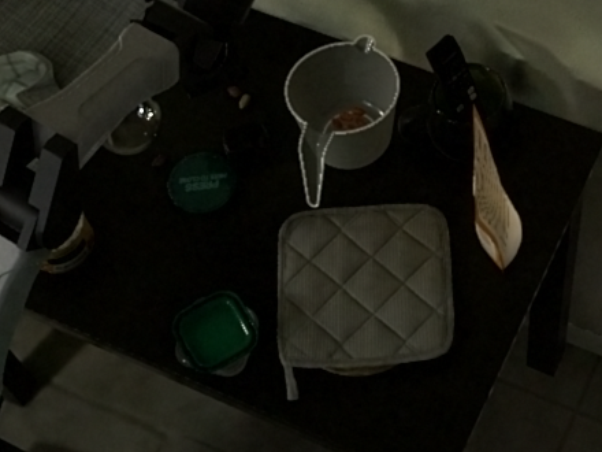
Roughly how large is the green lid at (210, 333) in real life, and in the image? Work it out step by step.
Actual size ≈ 9.0 cm
Edges: (182, 350), (248, 313)
Size in the image = √((248 − 182)² + (350 − 313)²) = 76 px
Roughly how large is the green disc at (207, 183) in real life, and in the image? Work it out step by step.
Actual size ≈ 8.9 cm
Edges: (168, 183), (237, 183)
Size in the image = 237 − 168 = 69 px
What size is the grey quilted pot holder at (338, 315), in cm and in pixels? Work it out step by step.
Actual size ≈ 21.0 cm
Edges: (277, 306), (452, 294)
Size in the image = √((452 − 277)² + (306 − 294)²) = 175 px
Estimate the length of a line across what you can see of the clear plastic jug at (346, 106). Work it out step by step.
Actual size ≈ 15.6 cm
Edges: (333, 43), (359, 168)
Size in the image = √((359 − 333)² + (168 − 43)²) = 128 px
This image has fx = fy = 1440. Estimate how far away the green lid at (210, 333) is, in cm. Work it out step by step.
Depth = focal length × actual size / size in the image = 1440 × 9.0 / 76 = 170.5 cm
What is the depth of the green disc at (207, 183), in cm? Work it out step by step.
Depth = focal length × actual size / size in the image = 1440 × 8.9 / 69 = 185.7 cm
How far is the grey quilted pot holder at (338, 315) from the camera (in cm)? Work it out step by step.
Depth = focal length × actual size / size in the image = 1440 × 21.0 / 175 = 172.8 cm
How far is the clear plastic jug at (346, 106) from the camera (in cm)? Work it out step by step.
Depth = focal length × actual size / size in the image = 1440 × 15.6 / 128 = 175.5 cm
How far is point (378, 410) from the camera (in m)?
1.690
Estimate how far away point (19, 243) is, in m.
1.466
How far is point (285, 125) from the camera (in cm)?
185.3
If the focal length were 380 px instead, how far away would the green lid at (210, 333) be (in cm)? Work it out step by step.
Depth = focal length × actual size / size in the image = 380 × 9.0 / 76 = 45.0 cm
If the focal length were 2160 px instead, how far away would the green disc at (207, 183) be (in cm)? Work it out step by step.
Depth = focal length × actual size / size in the image = 2160 × 8.9 / 69 = 278.6 cm
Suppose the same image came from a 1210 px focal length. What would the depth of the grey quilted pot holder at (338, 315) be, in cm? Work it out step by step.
Depth = focal length × actual size / size in the image = 1210 × 21.0 / 175 = 145.2 cm
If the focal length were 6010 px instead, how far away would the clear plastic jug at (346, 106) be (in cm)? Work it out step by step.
Depth = focal length × actual size / size in the image = 6010 × 15.6 / 128 = 732.5 cm
